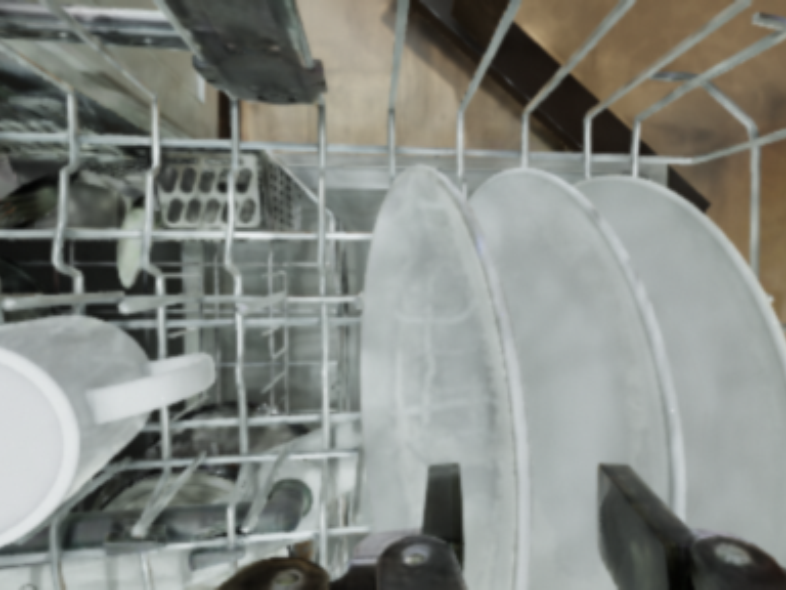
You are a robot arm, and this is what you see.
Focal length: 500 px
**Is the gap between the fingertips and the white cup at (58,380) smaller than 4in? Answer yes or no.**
no

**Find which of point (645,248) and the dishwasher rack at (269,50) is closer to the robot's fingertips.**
My pick is point (645,248).

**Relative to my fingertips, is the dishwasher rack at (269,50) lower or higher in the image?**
In the image, the dishwasher rack at (269,50) appears higher than the fingertips.

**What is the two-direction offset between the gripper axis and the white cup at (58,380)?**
Shift 6.6in left and 0.6in up.

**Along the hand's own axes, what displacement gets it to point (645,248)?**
The gripper should go 2.3in right, 2.6in up and 3.2in forward.

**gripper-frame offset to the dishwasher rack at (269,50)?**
Go 3.8in left, 6.0in up and 4.2in forward.

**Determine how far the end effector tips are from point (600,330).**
Roughly 2.7in.

